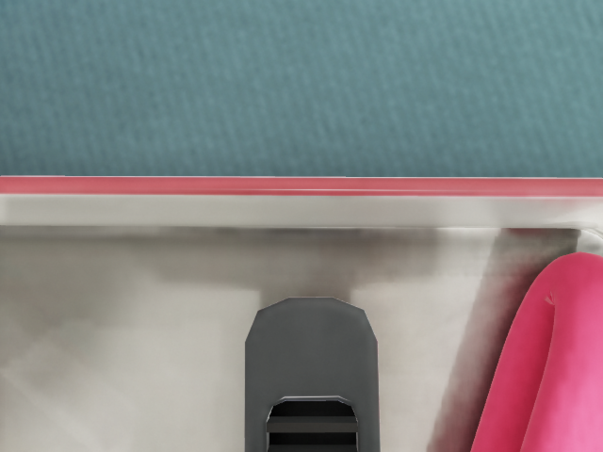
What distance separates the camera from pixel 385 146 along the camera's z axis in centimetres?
15.5

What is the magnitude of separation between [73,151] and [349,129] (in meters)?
0.070

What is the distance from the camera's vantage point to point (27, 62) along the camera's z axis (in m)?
0.159

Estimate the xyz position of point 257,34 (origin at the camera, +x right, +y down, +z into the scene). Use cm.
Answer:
(-1.1, -4.9, 15.8)

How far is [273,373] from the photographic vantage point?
0.316ft

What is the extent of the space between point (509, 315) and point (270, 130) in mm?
74

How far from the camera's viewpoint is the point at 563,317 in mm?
122

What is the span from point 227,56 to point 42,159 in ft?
0.175

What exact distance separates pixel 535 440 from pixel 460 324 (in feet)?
0.121

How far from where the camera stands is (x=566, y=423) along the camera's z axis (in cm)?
11.3

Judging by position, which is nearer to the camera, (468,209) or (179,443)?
(468,209)

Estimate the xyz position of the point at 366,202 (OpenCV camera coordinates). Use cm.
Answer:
(1.1, -0.4, 10.7)

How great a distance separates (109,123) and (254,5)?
0.157 ft

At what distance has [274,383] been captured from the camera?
0.315 feet

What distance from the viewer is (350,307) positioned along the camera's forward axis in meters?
0.097

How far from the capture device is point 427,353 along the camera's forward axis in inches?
5.84

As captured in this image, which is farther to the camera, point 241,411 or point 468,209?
point 241,411

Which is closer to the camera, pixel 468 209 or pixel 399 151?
pixel 468 209

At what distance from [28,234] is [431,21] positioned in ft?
0.374

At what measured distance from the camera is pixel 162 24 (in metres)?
0.159

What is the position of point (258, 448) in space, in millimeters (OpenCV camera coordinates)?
(-7, 34, 95)
